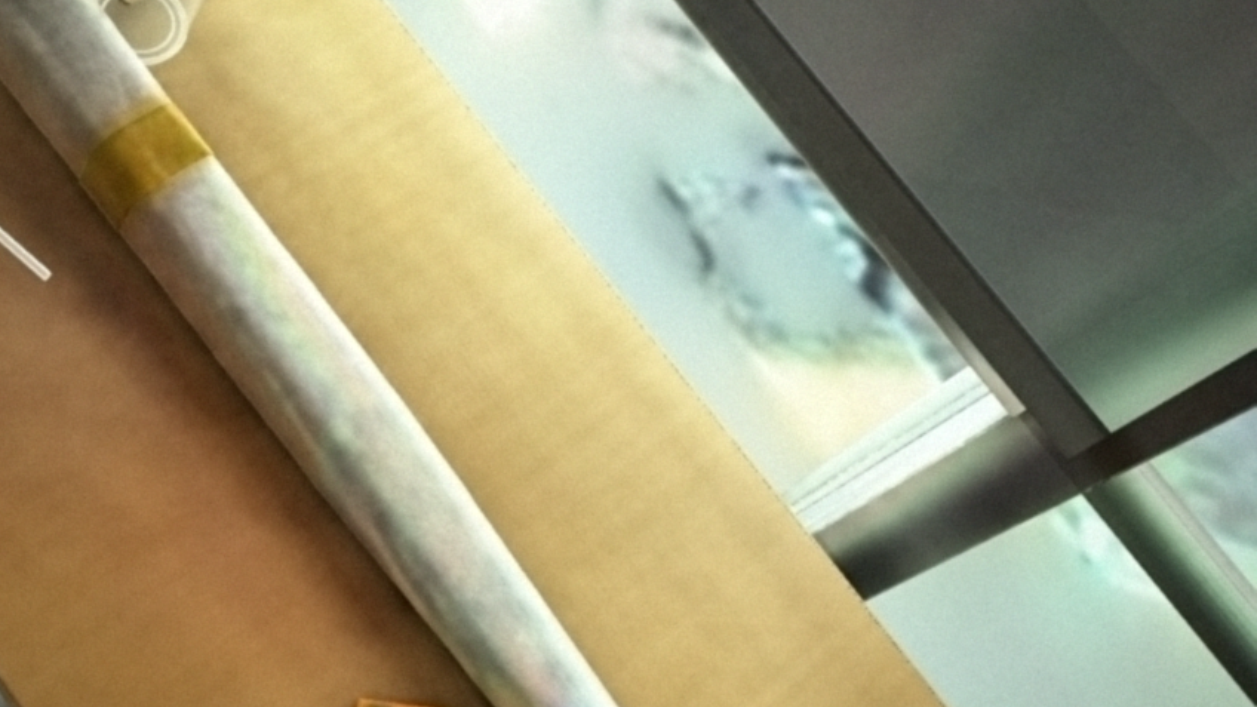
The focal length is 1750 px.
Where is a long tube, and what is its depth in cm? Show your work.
Position in the image: (489, 629)
Edge pixels: (149, 270), (245, 197)
Size in pixels = √((245 - 149)² + (270 - 197)²) = 121 px
Real size ≈ 7.2 cm
Distance from the camera = focal length · real size / size in pixels = 1750 · 7.2 / 121 = 104.1 cm
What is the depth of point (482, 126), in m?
1.17
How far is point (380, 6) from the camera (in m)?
1.18
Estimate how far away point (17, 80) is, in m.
1.04
